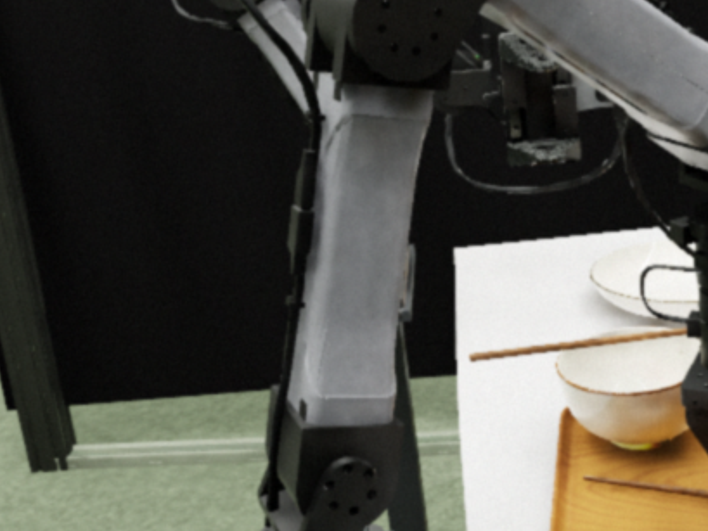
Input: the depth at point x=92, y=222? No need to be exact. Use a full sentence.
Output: The distance from the camera to point x=92, y=222 comes out to 2.3 meters.
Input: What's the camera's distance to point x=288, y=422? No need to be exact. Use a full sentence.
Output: The range from the camera to point x=288, y=422 is 0.7 meters.
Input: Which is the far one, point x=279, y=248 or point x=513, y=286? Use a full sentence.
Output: From the camera's viewpoint, the farther of point x=279, y=248 and point x=513, y=286 is point x=279, y=248.
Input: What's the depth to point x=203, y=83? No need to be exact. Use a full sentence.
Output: Point x=203, y=83 sits 2.2 meters from the camera.
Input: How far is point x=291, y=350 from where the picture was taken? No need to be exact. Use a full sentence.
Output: Point x=291, y=350 lies at roughly 0.7 meters from the camera.
